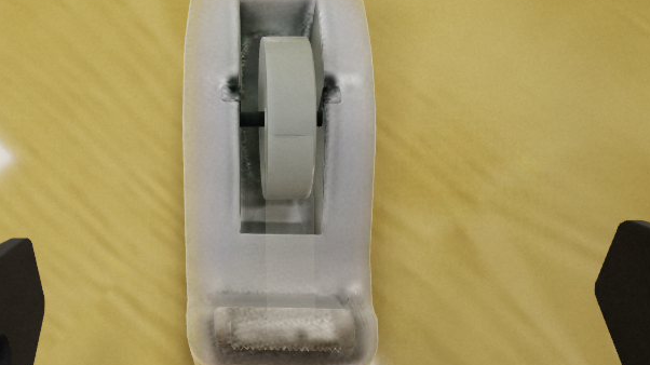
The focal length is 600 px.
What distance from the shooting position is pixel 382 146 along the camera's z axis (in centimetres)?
21.4

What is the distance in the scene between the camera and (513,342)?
19.3 cm

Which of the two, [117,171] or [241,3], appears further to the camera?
[117,171]

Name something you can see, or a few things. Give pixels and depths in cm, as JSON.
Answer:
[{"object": "grey tape dispenser", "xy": [262, 240], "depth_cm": 16.7}]

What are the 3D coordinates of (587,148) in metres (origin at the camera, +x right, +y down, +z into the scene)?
(0.089, -0.012, 0.224)

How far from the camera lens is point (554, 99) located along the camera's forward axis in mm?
230

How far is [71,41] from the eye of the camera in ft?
0.709

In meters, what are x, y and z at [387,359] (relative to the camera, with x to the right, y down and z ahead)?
(0.018, 0.053, 0.186)

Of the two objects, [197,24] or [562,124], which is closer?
[197,24]

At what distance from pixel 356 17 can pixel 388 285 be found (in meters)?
0.082

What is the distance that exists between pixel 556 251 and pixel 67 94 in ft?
0.572

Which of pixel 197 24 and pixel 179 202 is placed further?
pixel 179 202

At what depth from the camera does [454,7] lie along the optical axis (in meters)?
0.242

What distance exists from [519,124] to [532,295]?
6.1 cm

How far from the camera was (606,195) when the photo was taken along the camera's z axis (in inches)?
8.55

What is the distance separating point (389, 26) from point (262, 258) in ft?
0.370

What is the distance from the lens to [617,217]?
0.215 m

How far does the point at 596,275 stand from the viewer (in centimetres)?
20.5
